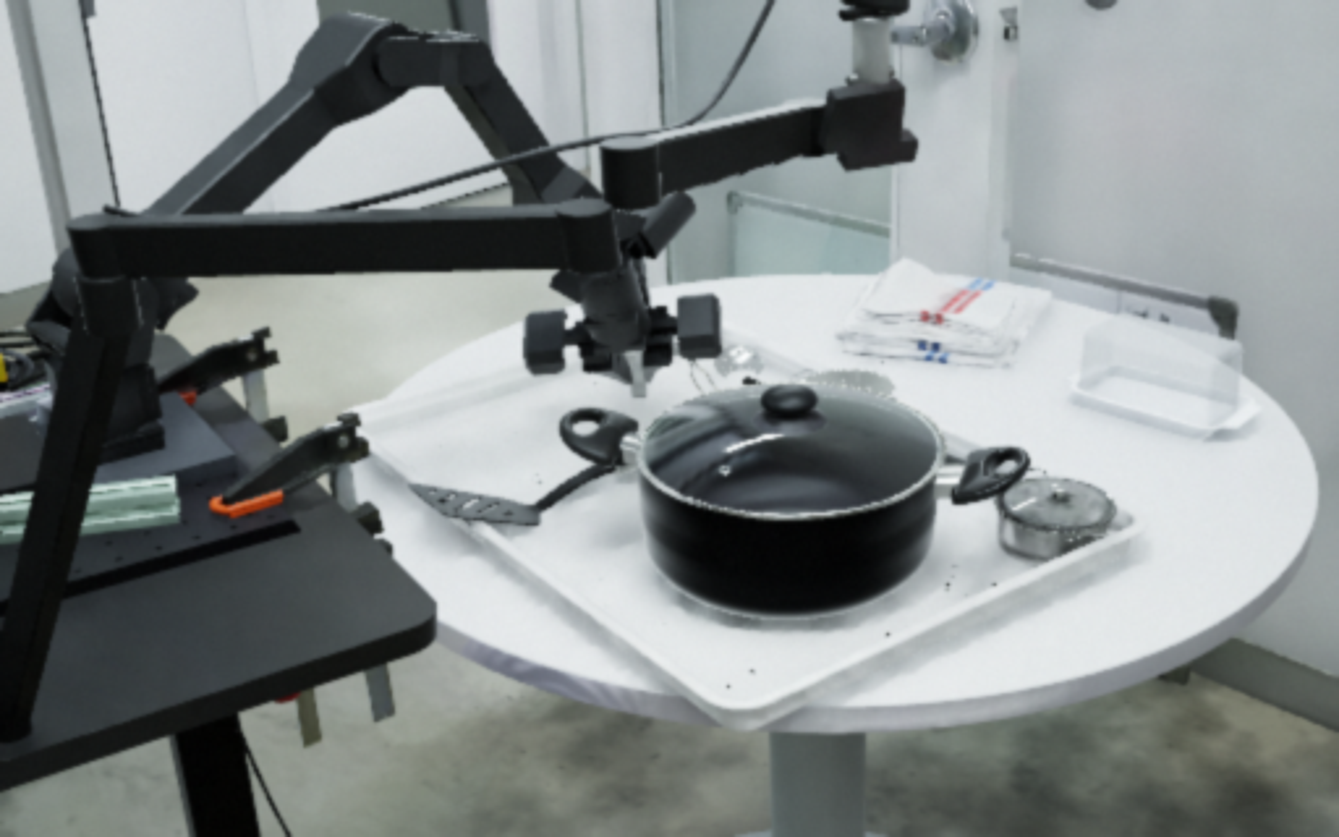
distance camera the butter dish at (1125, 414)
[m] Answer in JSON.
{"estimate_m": 1.63}
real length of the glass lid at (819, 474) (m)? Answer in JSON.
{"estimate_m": 0.25}
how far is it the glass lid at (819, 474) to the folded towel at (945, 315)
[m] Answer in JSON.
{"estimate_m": 0.53}
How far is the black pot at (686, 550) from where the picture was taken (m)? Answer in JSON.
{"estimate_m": 1.30}
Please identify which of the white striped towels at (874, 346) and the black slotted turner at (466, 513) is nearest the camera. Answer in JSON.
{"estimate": "black slotted turner"}
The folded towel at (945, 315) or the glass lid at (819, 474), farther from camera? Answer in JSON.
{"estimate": "folded towel"}
